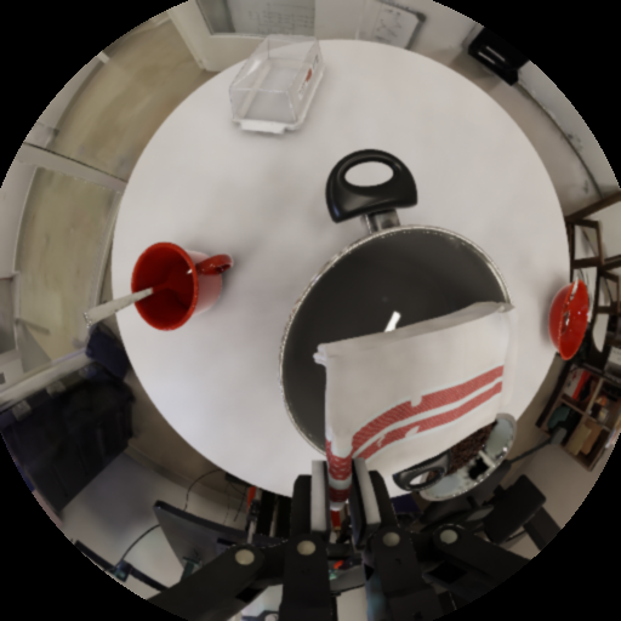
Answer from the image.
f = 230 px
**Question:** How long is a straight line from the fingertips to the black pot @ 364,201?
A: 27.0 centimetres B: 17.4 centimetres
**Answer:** B

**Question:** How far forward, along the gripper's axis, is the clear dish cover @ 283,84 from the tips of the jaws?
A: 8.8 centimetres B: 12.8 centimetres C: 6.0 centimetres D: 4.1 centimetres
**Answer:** B

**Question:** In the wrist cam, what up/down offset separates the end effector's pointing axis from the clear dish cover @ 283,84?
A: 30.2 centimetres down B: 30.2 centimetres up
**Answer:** B

